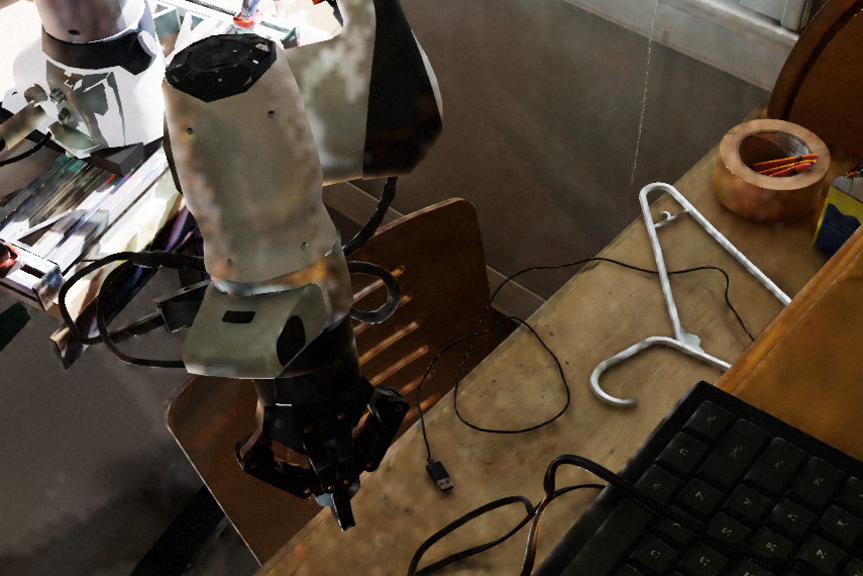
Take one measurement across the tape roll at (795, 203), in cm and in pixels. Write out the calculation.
Physical size ≈ 11.5 cm
Edges: (716, 157), (823, 184)
Size in pixels = √((823 − 716)² + (184 − 157)²) = 110 px
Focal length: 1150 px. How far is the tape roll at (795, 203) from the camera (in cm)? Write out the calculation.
Distance from the camera = focal length × physical size / size in pixels = 1150 × 11.5 / 110 = 120.2 cm
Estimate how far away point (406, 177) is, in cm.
212.7
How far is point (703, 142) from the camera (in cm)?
156.7
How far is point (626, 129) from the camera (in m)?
1.655
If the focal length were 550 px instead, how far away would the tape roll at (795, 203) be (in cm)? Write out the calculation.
Distance from the camera = focal length × physical size / size in pixels = 550 × 11.5 / 110 = 57.5 cm
